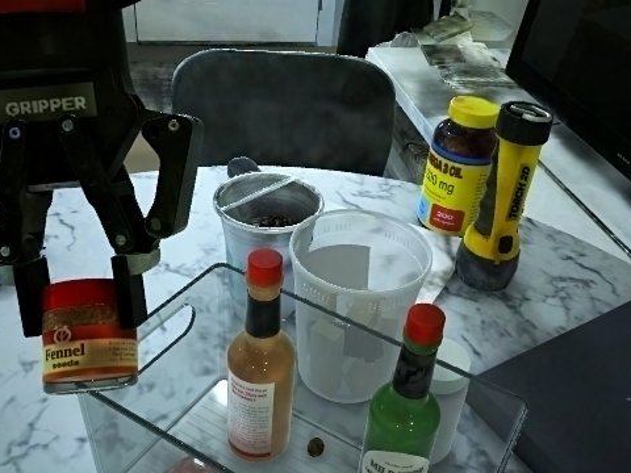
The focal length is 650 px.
Between the small container located at (72, 352) and the orange hot sauce bottle located at (262, 431), which is nearer the lens?
A: the orange hot sauce bottle
B: the small container

B

Between the green hot sauce bottle located at (392, 427) and the point at (197, 262), which is nearer the lens?
A: the point at (197, 262)
B: the green hot sauce bottle located at (392, 427)

B

Between the point at (377, 423) and the point at (585, 25), which is nearer the lens?
A: the point at (585, 25)
B: the point at (377, 423)

B

Between the point at (467, 104) and the point at (32, 313), which is nearer the lens?
A: the point at (467, 104)
B: the point at (32, 313)

B

